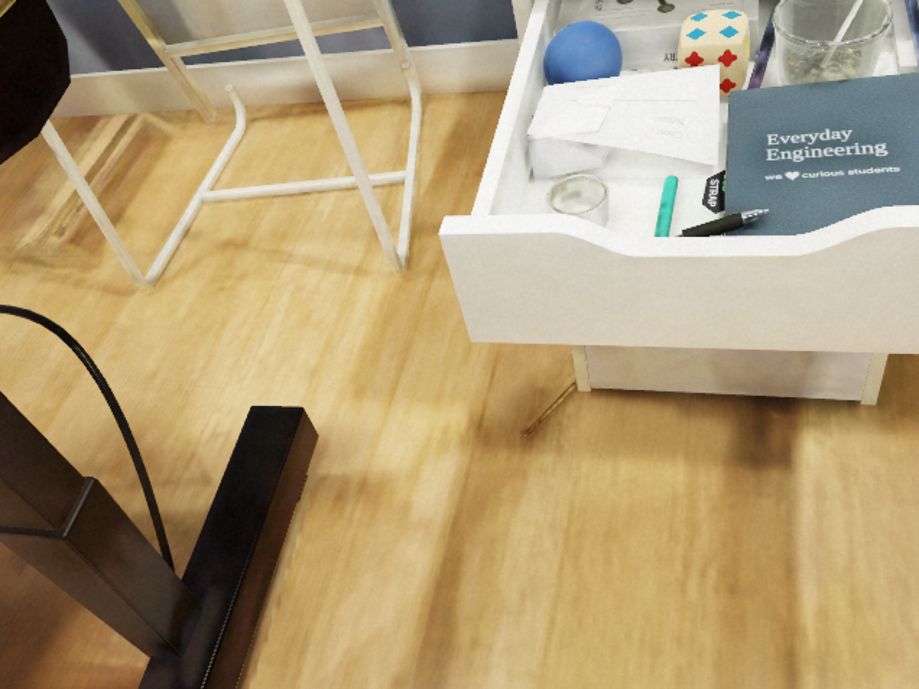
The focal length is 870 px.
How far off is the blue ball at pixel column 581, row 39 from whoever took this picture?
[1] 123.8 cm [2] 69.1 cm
2
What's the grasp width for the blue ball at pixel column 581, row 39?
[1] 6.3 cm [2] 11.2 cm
1
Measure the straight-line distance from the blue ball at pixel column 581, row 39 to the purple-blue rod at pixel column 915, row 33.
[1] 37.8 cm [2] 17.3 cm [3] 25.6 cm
3
